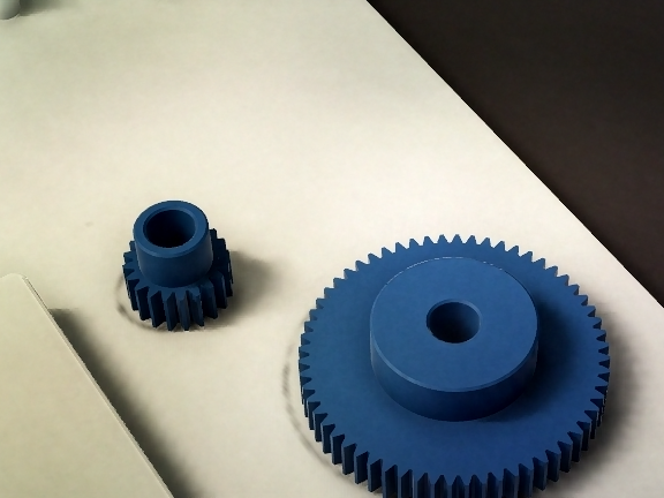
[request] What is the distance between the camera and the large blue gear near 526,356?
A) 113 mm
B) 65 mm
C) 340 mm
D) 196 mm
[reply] C)
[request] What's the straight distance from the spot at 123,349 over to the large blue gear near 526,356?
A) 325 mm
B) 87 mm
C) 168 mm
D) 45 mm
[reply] B)
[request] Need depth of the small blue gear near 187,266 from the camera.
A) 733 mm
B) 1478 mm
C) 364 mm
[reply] C)
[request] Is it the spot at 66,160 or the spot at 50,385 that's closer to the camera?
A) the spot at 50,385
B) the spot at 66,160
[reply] A)
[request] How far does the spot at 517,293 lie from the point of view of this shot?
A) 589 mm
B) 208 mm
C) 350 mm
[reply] C)
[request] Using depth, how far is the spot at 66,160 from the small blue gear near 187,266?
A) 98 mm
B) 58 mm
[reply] B)
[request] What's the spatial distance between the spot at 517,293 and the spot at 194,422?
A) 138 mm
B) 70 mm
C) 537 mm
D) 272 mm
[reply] B)
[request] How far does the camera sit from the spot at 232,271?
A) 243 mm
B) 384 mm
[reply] B)
